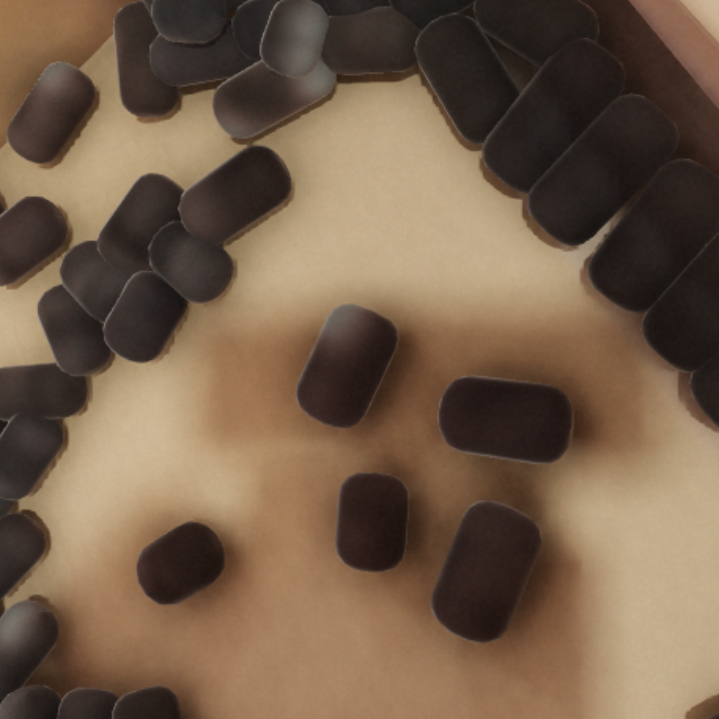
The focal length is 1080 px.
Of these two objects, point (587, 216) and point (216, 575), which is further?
point (216, 575)

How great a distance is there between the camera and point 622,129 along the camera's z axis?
20.5cm

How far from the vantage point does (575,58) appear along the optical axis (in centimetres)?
20.9

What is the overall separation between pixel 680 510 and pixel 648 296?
0.138 ft

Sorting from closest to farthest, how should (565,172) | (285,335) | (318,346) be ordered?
1. (565,172)
2. (318,346)
3. (285,335)

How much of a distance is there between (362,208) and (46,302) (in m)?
0.083

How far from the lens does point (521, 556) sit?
21.2 centimetres

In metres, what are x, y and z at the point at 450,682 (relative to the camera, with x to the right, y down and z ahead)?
(0.019, 0.067, 0.230)

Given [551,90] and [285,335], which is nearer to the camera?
[551,90]

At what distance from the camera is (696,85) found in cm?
21.6

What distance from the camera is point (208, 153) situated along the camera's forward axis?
0.263 m

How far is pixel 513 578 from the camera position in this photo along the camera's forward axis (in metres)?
0.212

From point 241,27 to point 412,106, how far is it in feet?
0.143

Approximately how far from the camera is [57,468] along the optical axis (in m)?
0.277

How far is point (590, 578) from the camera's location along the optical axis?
21.9 centimetres

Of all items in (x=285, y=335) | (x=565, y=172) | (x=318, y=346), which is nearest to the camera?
(x=565, y=172)

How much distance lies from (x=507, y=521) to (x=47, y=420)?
12.2 centimetres

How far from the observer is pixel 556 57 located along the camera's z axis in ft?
0.698

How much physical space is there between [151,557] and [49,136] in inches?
4.34

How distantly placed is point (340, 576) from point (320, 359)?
0.050 metres

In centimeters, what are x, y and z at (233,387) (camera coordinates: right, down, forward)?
(-3.0, 0.7, 25.6)

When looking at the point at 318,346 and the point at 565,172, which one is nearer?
the point at 565,172

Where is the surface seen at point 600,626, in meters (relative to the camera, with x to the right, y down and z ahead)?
(0.047, 0.052, 0.218)
